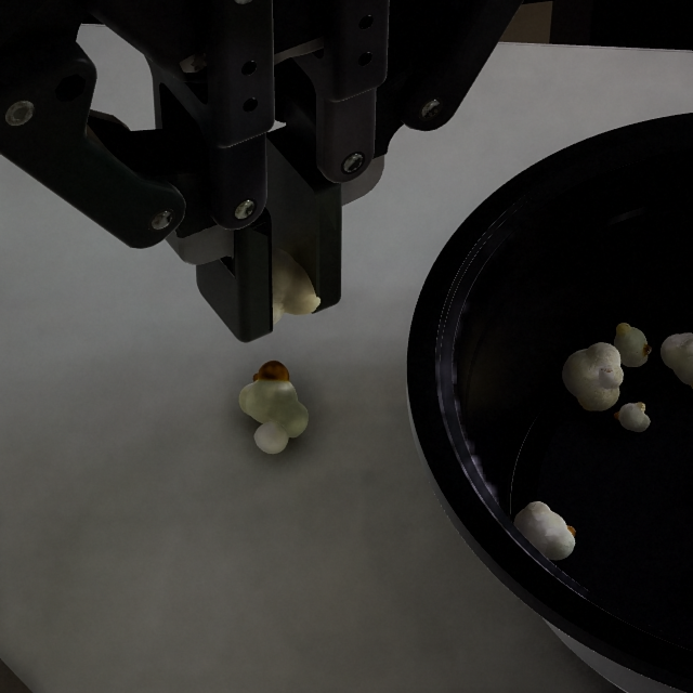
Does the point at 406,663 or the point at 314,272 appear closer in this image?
the point at 314,272

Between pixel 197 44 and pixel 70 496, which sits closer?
pixel 197 44

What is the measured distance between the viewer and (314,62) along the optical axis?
45.8 cm

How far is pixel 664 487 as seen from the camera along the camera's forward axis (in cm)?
57.9

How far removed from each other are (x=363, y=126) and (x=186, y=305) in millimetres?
167

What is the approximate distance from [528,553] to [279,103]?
109 millimetres

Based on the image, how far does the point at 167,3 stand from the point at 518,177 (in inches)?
6.90

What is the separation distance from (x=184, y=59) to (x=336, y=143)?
0.149 feet

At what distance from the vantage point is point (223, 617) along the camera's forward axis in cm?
55.8

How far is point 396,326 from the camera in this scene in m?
0.623

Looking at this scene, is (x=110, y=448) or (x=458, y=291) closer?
(x=458, y=291)

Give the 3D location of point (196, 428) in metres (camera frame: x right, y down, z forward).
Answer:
(-0.038, 0.021, 0.598)

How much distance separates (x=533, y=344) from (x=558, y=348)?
0.43 inches

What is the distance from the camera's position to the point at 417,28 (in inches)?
19.21

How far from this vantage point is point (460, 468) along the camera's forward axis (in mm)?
517

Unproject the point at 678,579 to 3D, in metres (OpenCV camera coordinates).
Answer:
(0.079, 0.055, 0.560)

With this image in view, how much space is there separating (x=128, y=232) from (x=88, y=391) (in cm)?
15.9

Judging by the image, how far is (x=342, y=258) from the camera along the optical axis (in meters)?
0.640

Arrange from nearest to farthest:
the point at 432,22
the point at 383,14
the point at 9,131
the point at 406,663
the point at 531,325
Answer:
1. the point at 9,131
2. the point at 383,14
3. the point at 432,22
4. the point at 406,663
5. the point at 531,325

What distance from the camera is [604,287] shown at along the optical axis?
0.602 metres

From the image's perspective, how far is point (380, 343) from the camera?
0.618 m

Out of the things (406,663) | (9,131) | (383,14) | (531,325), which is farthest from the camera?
(531,325)

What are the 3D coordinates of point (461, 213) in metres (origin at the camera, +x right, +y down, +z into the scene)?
(0.032, -0.037, 0.652)
